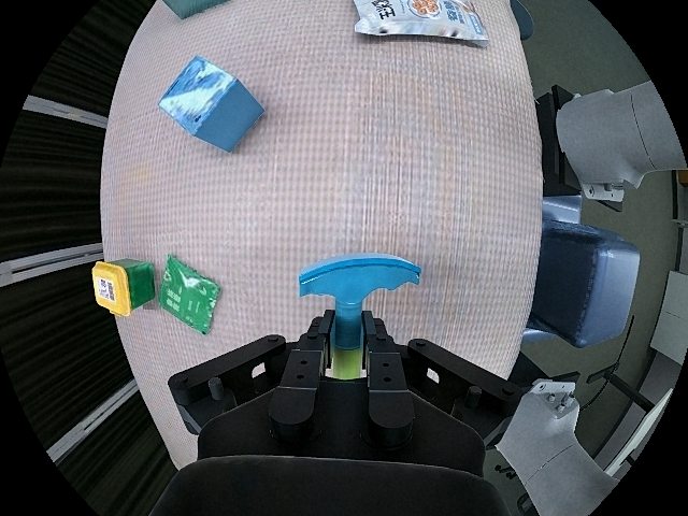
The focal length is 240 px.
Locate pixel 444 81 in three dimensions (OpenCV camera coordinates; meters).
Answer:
(0.128, -0.225, 0.236)

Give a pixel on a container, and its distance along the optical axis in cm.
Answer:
(115, 278), 21.6 cm

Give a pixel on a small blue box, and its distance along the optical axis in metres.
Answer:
(194,100), 0.172 metres

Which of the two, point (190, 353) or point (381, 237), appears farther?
point (190, 353)

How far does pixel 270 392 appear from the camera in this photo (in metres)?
0.07

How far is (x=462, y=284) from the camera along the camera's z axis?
0.917ft

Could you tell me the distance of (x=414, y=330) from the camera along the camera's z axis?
291 millimetres

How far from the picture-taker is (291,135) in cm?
25.7

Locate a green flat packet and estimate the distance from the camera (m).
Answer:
[197, 299], 0.286 m

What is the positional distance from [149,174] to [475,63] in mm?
492

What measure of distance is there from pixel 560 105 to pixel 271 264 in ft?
1.60

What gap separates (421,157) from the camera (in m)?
0.26

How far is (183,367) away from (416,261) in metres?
0.40

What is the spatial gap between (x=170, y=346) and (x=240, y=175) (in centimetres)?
29.6

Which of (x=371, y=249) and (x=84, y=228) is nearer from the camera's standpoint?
(x=371, y=249)

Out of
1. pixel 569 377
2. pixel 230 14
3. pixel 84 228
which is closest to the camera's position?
pixel 230 14

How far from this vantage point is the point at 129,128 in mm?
254

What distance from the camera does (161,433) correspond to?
368 mm

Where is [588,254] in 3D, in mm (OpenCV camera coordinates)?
(417, -6, 269)

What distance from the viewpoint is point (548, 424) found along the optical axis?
0.723 ft
